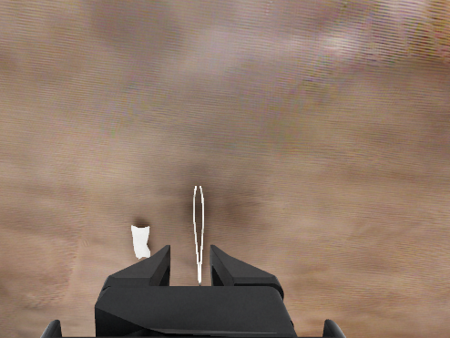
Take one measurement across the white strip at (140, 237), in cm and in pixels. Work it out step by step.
Physical size: about 2.3 cm
Edge pixels: (140, 227), (141, 256)
Apparent size = sqrt((141 - 140)^2 + (256 - 227)^2) = 29 px
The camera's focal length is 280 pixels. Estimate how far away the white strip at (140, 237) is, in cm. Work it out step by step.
Depth = focal length * physical size / apparent size = 280 * 2.3 / 29 = 22.2 cm
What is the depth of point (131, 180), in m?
0.203
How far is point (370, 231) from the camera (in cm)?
21.4
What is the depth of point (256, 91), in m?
0.188
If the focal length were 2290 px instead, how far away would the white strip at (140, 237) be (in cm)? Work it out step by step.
Depth = focal length * physical size / apparent size = 2290 * 2.3 / 29 = 181.6 cm
